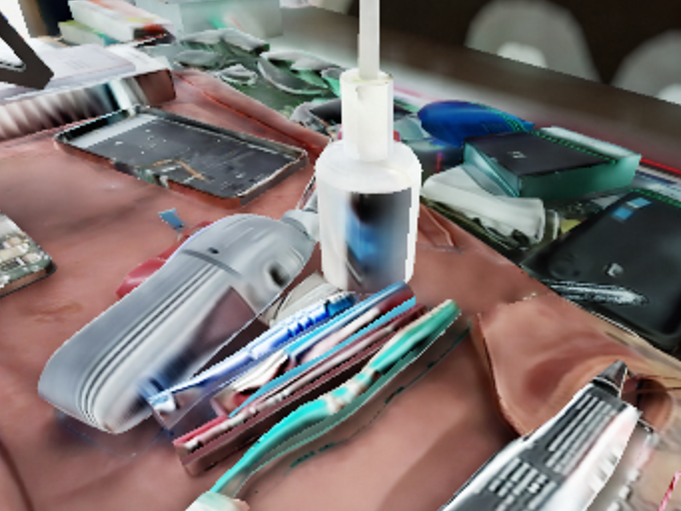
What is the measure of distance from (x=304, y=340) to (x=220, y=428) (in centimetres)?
4.8

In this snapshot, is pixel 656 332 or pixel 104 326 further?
pixel 656 332

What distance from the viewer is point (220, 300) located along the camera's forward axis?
225 mm

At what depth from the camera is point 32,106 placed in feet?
1.321

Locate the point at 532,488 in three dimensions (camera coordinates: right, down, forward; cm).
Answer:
(6.6, 7.9, 15.4)

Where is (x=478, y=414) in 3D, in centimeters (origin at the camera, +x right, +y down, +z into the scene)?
(5.9, 6.7, 19.3)

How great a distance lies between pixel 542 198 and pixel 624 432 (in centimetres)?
19.6

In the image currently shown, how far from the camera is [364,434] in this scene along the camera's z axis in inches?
7.42

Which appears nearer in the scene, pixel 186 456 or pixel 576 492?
pixel 576 492

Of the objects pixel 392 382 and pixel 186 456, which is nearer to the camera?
pixel 186 456

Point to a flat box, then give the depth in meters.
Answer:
(598,164), 0.329 meters

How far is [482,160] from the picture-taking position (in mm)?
348

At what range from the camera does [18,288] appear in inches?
10.40

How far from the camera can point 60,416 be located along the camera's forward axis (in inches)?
7.98

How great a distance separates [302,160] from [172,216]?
102mm

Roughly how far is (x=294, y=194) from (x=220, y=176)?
0.188 ft

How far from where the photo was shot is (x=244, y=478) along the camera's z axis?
0.559ft

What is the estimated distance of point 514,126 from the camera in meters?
0.378
